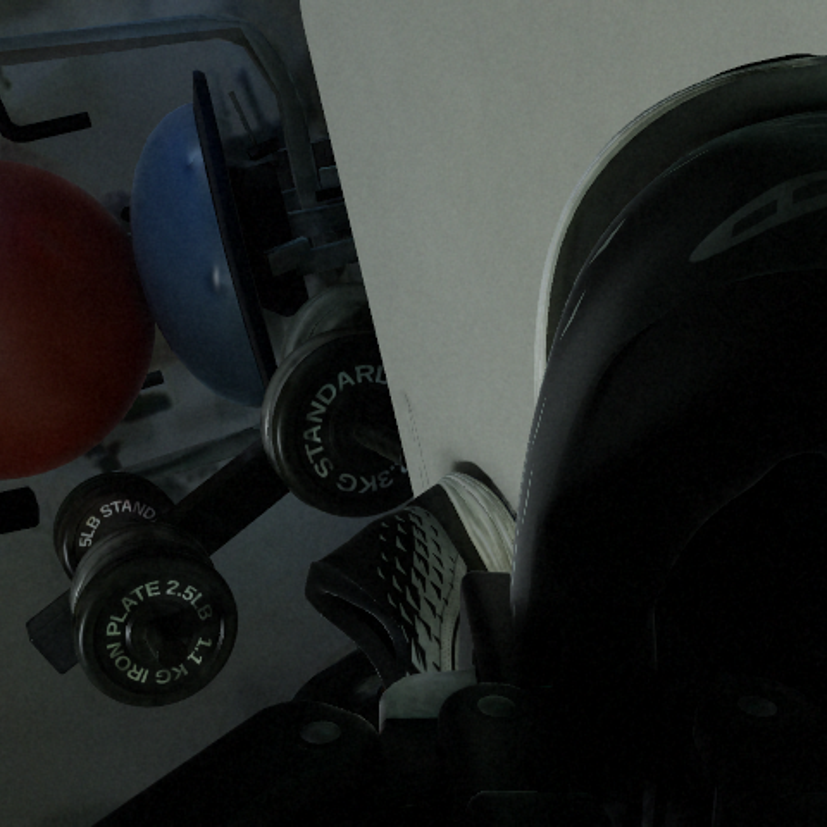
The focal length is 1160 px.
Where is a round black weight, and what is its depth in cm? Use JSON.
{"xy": [181, 633], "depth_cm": 92.2}
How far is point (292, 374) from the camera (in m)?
0.983
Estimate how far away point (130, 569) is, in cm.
89.7
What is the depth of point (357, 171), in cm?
65.5
